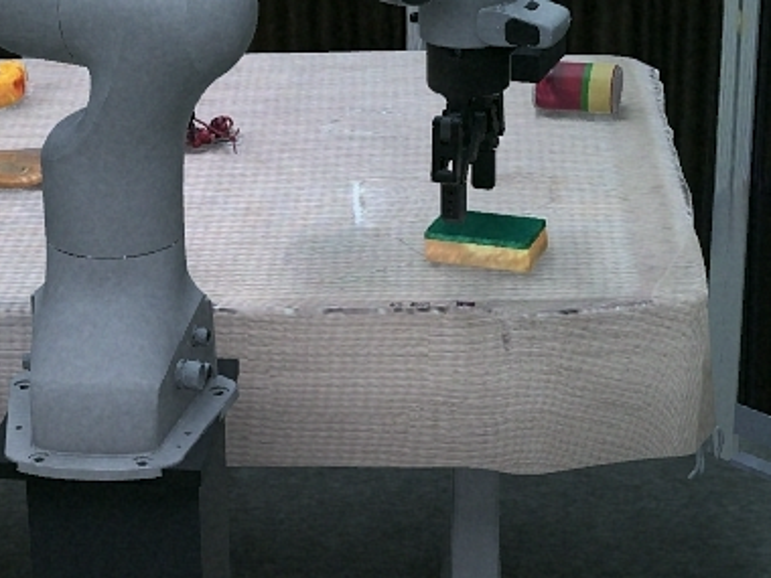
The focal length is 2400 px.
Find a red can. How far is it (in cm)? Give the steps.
Location: (605, 84)
Edge pixels: (577, 60), (577, 111)
Span in pixels = 111 - 60 = 51 px
Real span ≈ 5.4 cm
Depth = focal length · real span / span in pixels = 2400 · 5.4 / 51 = 254.1 cm
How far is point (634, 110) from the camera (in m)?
2.588
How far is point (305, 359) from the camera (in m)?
2.154
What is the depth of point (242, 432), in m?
2.193
